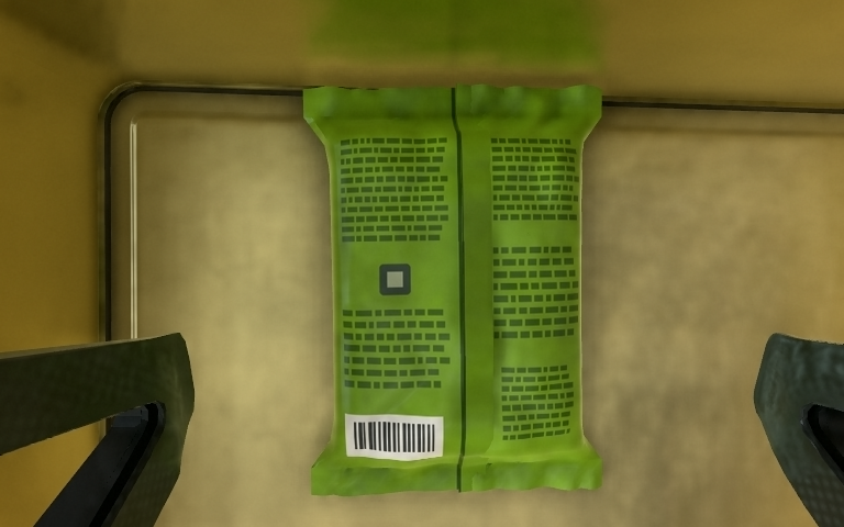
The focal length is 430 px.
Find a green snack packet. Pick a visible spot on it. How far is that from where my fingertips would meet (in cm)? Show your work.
Where the fingertips would meet: at (471, 372), depth ≈ 7.1 cm
Green snack packet: at (425, 262), depth ≈ 11.3 cm
Forward = object depth − fingertip depth = 11.3 − 7.1 = 4.2 cm
Right of the fingertips ≈ -0.7 cm
Down from the fingertips ≈ -1.8 cm
Total distance = √(forward² + right² + down²) = √(4.2² + (-0.7)² + (-1.8)²) = 4.6 cm
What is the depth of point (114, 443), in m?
0.060
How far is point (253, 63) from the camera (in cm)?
11.9
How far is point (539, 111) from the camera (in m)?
0.124
